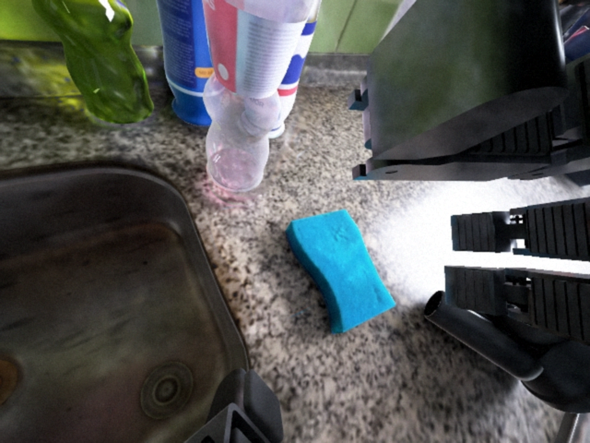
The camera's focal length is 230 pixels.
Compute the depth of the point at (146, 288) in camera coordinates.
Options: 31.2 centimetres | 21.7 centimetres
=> 31.2 centimetres
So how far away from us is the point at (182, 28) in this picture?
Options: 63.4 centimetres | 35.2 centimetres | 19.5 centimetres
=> 19.5 centimetres
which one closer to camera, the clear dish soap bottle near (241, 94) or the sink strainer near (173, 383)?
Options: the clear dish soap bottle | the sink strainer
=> the clear dish soap bottle
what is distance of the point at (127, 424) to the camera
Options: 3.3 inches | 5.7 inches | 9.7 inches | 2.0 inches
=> 9.7 inches
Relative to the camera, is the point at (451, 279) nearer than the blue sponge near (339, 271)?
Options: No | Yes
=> Yes
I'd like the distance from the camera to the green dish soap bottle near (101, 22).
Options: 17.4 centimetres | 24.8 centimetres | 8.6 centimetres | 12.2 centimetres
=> 17.4 centimetres
